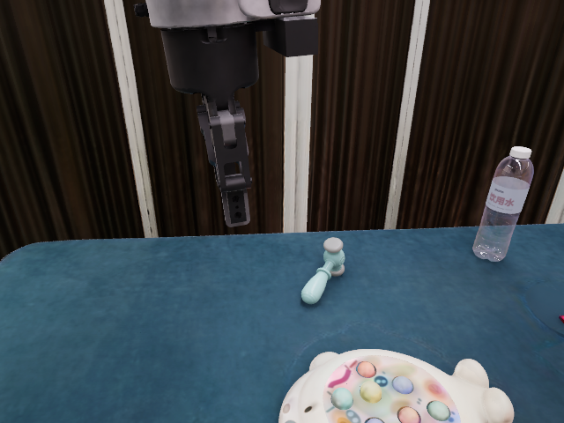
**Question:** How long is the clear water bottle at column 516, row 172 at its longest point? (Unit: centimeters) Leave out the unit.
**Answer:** 20.0

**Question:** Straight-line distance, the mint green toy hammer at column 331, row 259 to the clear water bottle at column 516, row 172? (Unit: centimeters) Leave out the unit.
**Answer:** 35.1

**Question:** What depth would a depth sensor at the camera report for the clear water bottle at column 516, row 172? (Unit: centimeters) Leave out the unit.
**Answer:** 68.3

